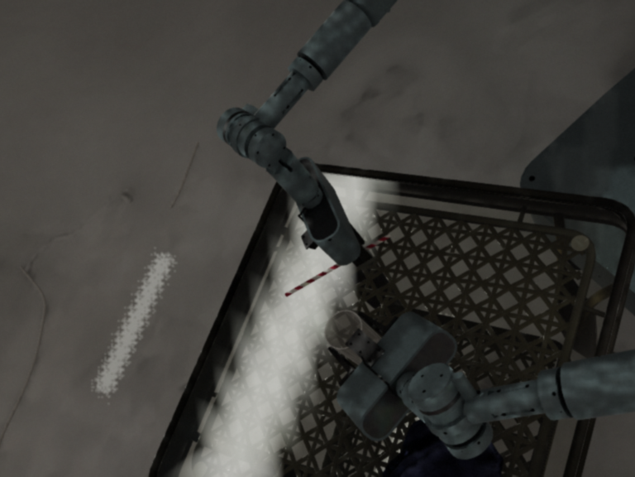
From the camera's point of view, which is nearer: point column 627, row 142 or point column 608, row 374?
Looks like point column 608, row 374.
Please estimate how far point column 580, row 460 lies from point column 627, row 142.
It's about 707 millimeters.
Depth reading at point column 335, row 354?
About 1009 millimeters from the camera.
